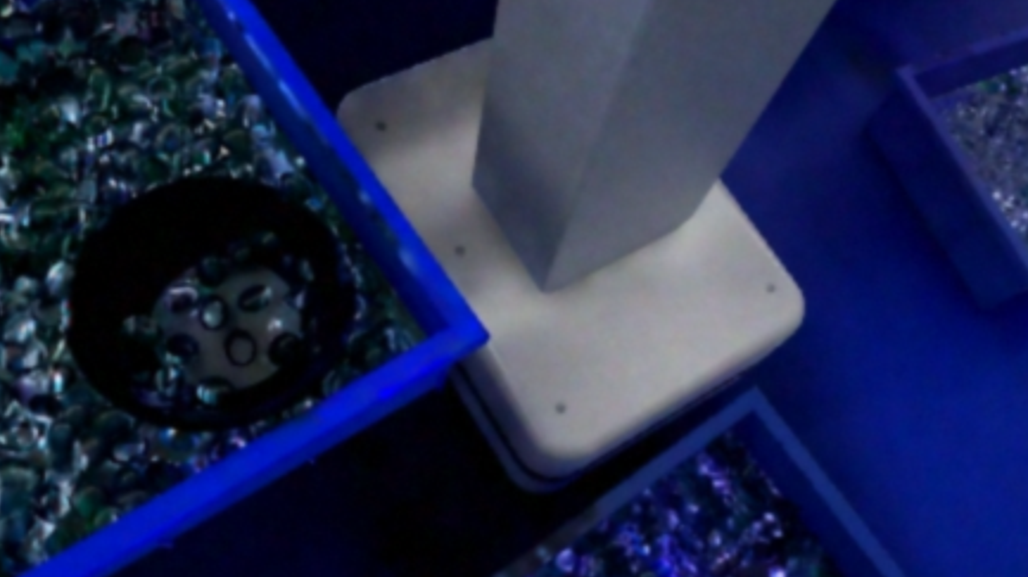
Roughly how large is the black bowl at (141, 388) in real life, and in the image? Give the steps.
True size: about 19.8 cm
Opposite edges: (61, 303), (355, 303)
Apparent size = 355 - 61 = 294 px
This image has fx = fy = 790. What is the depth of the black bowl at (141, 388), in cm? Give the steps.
Depth = focal length * true size / apparent size = 790 * 19.8 / 294 = 53.2 cm
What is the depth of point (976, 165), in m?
1.417
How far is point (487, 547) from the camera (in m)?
1.095
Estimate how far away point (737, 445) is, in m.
0.982
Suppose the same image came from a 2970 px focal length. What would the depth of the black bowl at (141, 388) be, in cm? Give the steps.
Depth = focal length * true size / apparent size = 2970 * 19.8 / 294 = 200.0 cm
